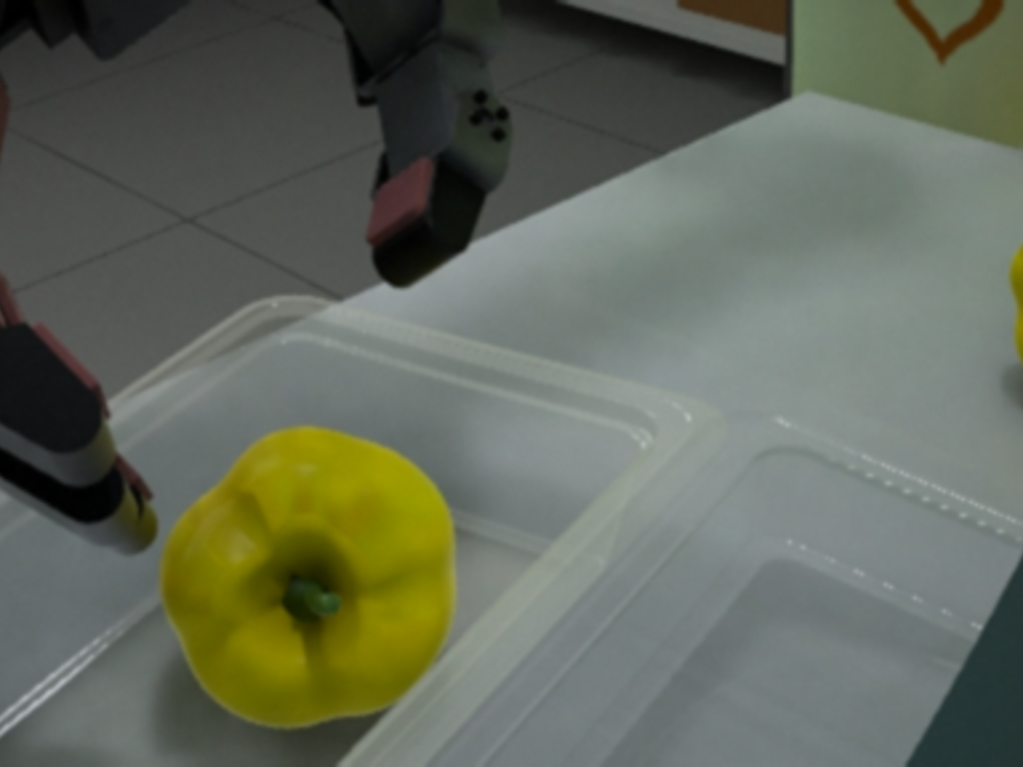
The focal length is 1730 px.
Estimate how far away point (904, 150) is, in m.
0.762
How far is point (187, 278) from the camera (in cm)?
234.0
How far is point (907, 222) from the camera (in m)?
0.703
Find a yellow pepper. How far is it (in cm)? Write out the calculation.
Pixel: (318, 520)
Endpoints: (206, 692), (424, 474)
Apparent span = √((424 − 206)² + (692 − 474)²) = 308 px
Actual span ≈ 8.0 cm
Distance = focal length × actual span ÷ apparent span = 1730 × 8.0 ÷ 308 = 44.9 cm
